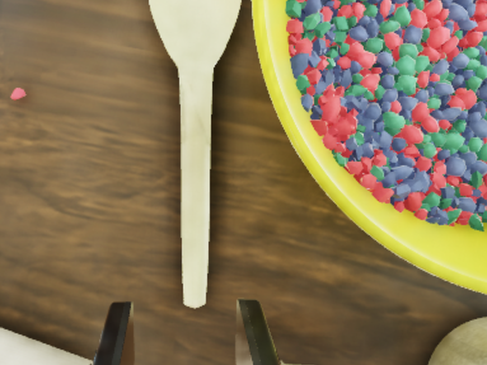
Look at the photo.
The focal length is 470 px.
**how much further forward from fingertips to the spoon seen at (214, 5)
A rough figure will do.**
~3 inches

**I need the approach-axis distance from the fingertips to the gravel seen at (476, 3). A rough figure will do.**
~3 inches

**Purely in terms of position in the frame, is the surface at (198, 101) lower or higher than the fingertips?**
higher

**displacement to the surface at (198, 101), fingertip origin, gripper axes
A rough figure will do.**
right 0 inches; up 2 inches; forward 3 inches

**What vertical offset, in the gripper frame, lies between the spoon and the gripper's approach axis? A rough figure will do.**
up 4 inches

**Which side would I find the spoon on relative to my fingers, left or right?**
right

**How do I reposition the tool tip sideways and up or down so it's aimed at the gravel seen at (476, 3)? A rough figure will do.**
right 4 inches; up 4 inches

